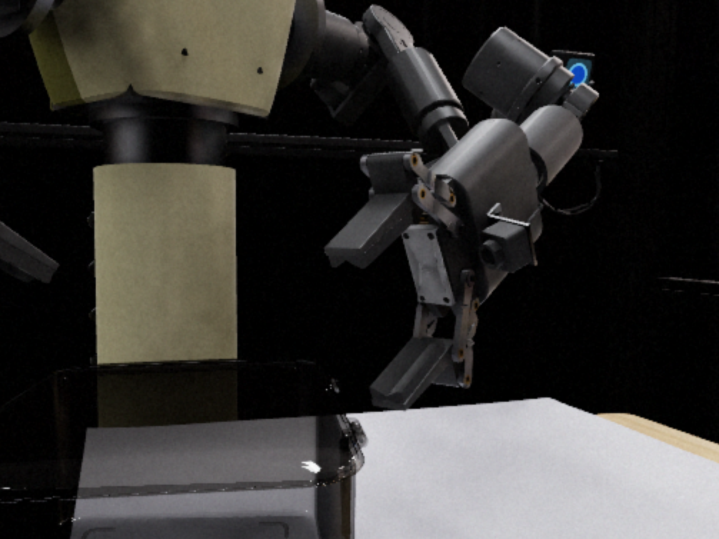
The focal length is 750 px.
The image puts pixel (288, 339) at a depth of 177.6 cm.
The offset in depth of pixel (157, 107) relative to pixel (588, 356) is -139.7 cm.
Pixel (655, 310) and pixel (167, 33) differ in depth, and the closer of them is pixel (167, 33).
